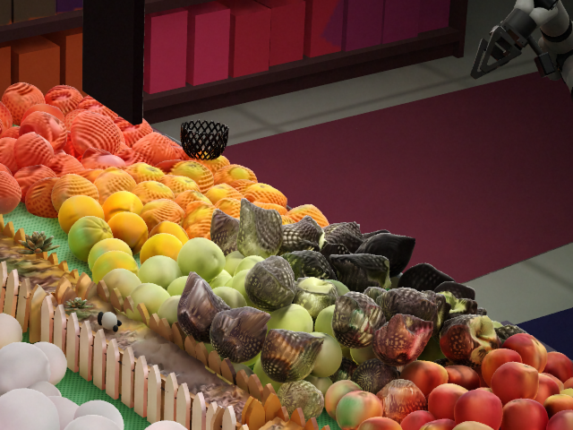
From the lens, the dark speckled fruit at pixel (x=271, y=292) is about 3.77 m away.
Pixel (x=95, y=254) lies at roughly 4.10 m from the camera.
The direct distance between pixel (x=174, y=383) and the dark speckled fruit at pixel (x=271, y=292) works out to 0.29 m.
